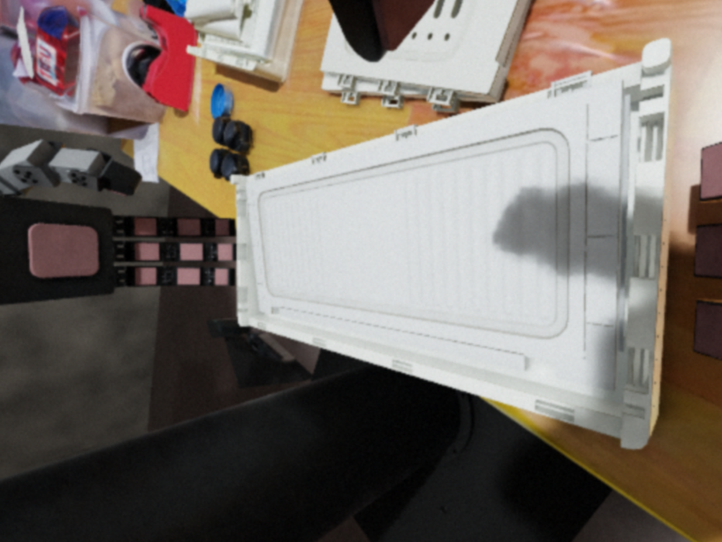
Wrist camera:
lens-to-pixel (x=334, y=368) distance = 78.3 cm
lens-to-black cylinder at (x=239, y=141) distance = 54.6 cm
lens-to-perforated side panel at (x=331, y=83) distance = 41.0 cm
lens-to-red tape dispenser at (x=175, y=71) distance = 69.5 cm
